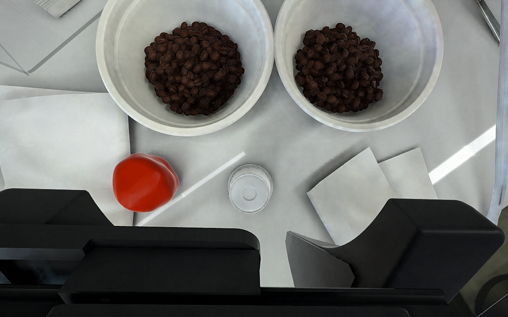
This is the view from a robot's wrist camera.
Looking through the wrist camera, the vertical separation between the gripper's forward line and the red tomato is 0.015 m up.
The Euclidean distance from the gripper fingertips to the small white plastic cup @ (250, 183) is 0.051 m.
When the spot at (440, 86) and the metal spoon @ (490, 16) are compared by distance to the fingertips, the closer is the spot at (440, 86).
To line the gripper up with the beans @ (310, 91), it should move 0.067 m to the right and 0.075 m up.
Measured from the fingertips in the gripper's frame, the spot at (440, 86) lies 0.226 m to the right, 0.073 m up and 0.149 m forward.
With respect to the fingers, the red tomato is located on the left.
